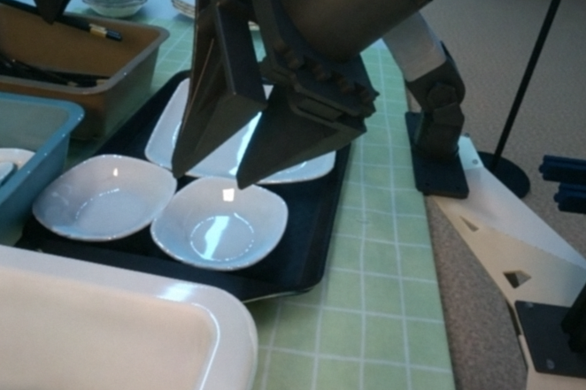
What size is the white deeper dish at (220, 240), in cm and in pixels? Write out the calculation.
Physical span ≈ 12.8 cm
Opposite edges: (160, 209), (280, 239)
Apparent span = √((280 - 160)² + (239 - 209)²) = 124 px
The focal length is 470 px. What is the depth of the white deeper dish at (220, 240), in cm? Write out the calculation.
Distance = focal length · physical span / apparent span = 470 · 12.8 / 124 = 48.5 cm
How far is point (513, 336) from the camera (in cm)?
132.3
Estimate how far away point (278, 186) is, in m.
0.58
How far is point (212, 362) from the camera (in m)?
0.24
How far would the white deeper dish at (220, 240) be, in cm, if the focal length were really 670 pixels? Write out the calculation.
Distance = focal length · physical span / apparent span = 670 · 12.8 / 124 = 69.2 cm
